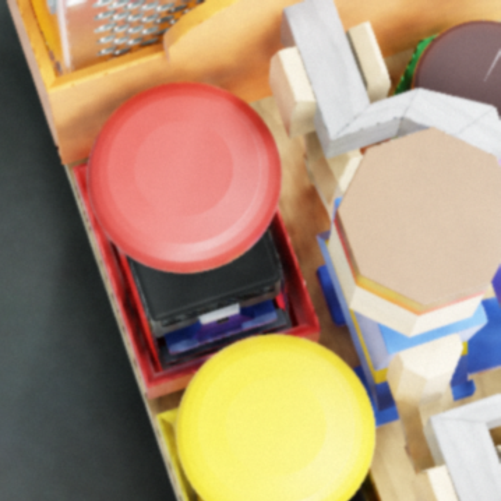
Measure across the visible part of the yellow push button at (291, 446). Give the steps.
Physical size ≈ 3.9 cm
Edge pixels: (177, 446), (373, 446)
Size in the image = 373 - 177 = 196 px
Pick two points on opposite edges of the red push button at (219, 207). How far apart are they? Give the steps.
Physical size ≈ 3.6 cm
Edge pixels: (114, 243), (281, 187)
Size in the image = √((281 - 114)² + (243 - 187)²) = 176 px
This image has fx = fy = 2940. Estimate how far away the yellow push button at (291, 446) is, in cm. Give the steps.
Depth = focal length · physical size / size in the image = 2940 · 3.9 / 196 = 58.5 cm
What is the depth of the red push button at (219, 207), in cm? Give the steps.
Depth = focal length · physical size / size in the image = 2940 · 3.6 / 176 = 60.1 cm
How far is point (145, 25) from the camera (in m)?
0.592
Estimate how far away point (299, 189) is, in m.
0.664
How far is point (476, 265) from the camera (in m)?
0.517
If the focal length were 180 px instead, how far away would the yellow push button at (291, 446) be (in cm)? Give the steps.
Depth = focal length · physical size / size in the image = 180 · 3.9 / 196 = 3.6 cm
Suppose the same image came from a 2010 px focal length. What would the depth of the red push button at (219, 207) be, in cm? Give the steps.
Depth = focal length · physical size / size in the image = 2010 · 3.6 / 176 = 41.1 cm
